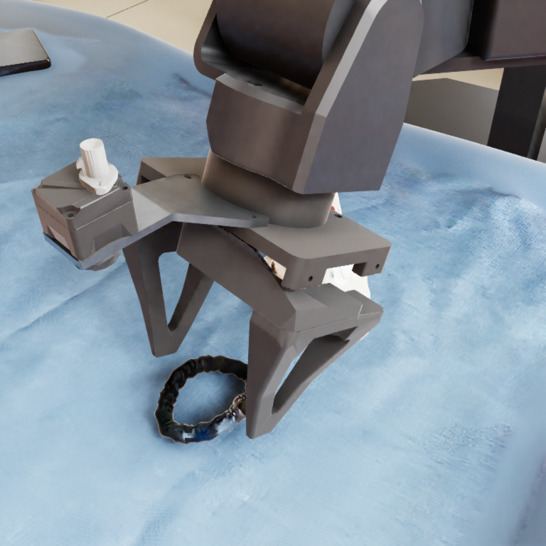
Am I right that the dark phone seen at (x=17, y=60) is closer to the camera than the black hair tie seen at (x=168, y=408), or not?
No.

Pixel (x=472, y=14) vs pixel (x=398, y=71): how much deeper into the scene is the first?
Around 0.047 m.

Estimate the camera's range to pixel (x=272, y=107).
Around 0.265 m.

